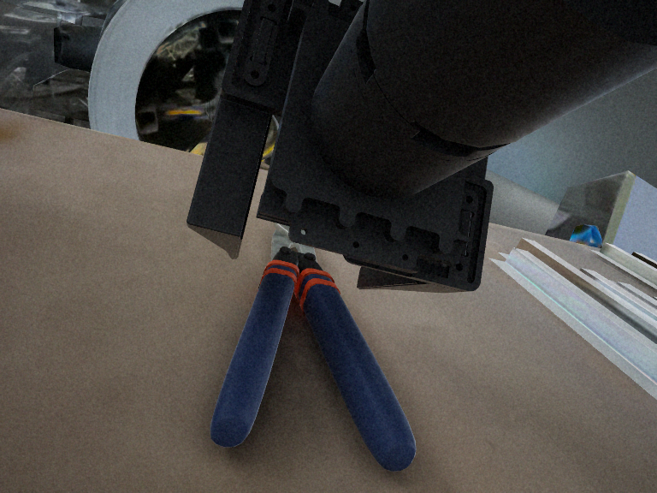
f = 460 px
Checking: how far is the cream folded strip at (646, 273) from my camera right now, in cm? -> 65.4 cm
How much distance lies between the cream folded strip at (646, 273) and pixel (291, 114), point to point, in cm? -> 68.2 cm
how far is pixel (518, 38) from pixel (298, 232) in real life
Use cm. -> 10.1 cm
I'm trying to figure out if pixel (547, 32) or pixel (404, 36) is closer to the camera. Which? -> pixel (547, 32)
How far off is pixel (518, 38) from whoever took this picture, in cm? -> 7.7 cm
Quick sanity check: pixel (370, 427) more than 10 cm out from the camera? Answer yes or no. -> yes
